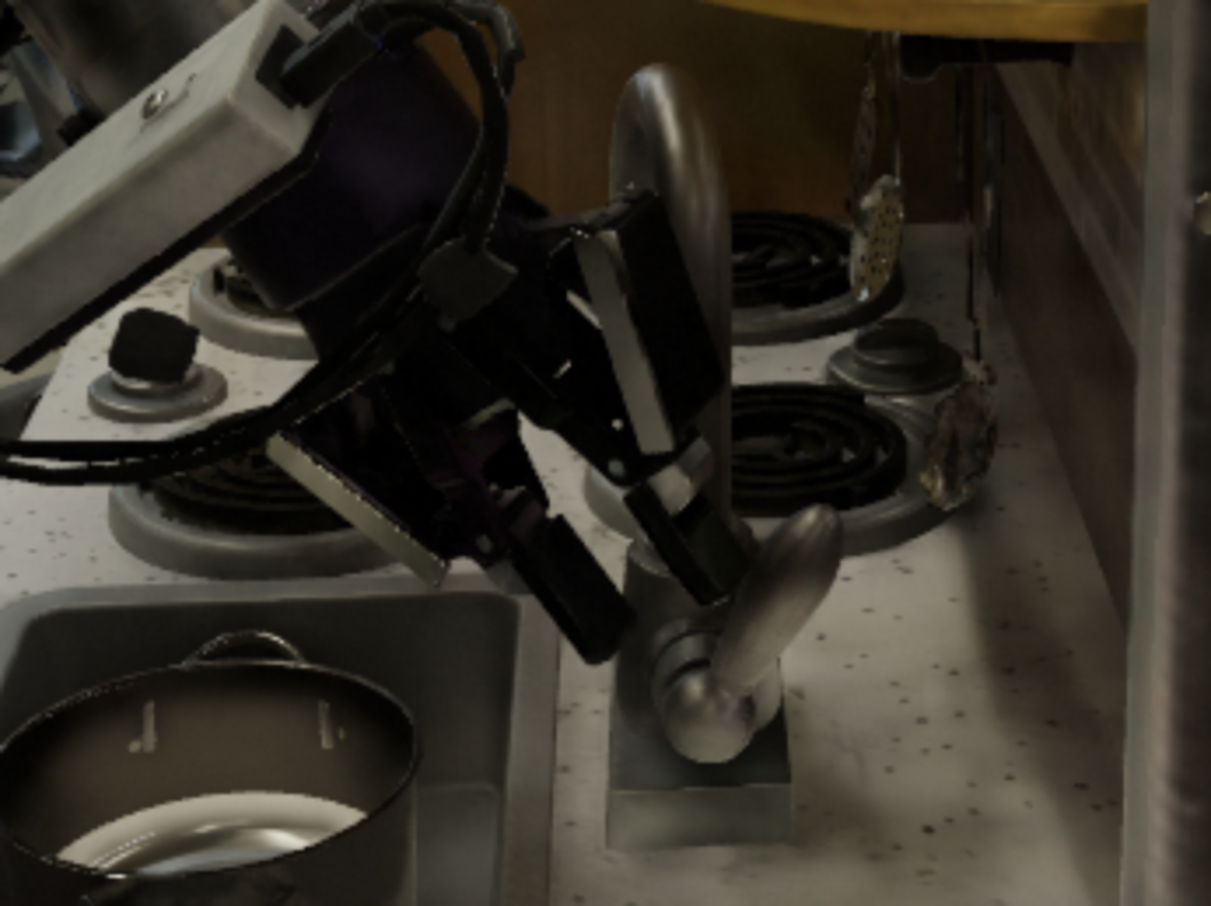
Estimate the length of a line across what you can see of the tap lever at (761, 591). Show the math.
Real size ≈ 7.4 cm
Edges: (678, 747), (807, 507)
Apparent size = √((807 − 678)² + (747 − 507)²) = 272 px
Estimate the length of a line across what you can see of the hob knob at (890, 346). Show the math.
Real size ≈ 3.5 cm
Edges: (850, 346), (940, 346)
Apparent size = 940 − 850 = 90 px
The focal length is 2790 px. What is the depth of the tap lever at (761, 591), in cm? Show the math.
Depth = focal length × real size ÷ apparent size = 2790 × 7.4 ÷ 272 = 75.9 cm
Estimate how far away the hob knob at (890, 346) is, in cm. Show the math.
Depth = focal length × real size ÷ apparent size = 2790 × 3.5 ÷ 90 = 108.5 cm
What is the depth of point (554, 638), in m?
0.872
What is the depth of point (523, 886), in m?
0.738
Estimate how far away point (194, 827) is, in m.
0.892
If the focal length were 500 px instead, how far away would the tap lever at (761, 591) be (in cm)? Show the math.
Depth = focal length × real size ÷ apparent size = 500 × 7.4 ÷ 272 = 13.6 cm
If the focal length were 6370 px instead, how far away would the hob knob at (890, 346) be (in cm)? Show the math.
Depth = focal length × real size ÷ apparent size = 6370 × 3.5 ÷ 90 = 247.7 cm
